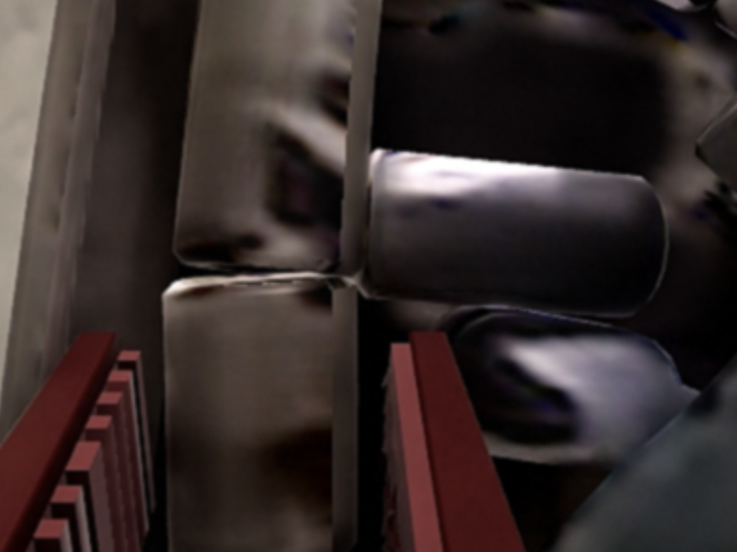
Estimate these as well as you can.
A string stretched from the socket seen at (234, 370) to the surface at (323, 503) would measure 18 millimeters.
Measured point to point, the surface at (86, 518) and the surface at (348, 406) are 32 millimeters apart.
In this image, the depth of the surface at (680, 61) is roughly 126 millimeters.
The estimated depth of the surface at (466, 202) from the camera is 95 millimeters.
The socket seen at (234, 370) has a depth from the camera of 88 millimeters.
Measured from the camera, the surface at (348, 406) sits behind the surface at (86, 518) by 22 millimeters.
